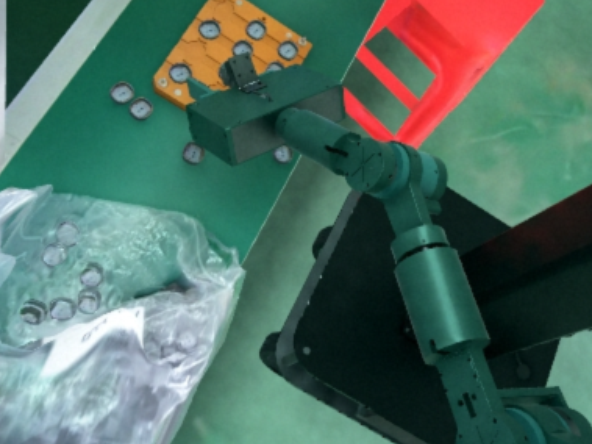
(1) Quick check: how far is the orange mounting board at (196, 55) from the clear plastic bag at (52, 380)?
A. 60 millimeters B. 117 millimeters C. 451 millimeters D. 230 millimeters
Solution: C
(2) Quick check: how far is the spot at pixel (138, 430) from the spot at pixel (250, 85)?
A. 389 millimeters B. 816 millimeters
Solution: A
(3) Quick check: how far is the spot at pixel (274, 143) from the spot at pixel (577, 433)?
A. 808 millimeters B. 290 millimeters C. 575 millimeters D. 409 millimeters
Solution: D
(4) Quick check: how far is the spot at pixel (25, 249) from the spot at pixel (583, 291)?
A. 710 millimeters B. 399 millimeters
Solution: A
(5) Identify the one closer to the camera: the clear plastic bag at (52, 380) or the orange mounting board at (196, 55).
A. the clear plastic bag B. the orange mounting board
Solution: A
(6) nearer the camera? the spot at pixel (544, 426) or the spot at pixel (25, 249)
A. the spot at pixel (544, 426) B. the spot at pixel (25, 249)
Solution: A
